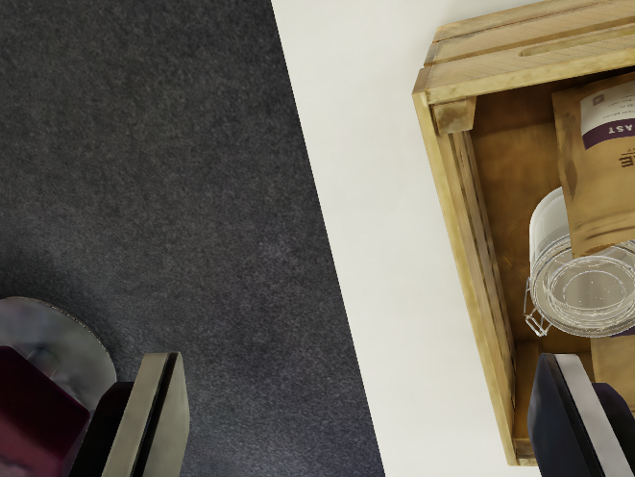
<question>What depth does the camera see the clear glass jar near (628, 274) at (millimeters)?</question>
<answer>509</answer>
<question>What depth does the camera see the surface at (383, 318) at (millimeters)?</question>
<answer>727</answer>
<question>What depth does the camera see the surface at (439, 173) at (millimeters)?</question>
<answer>464</answer>
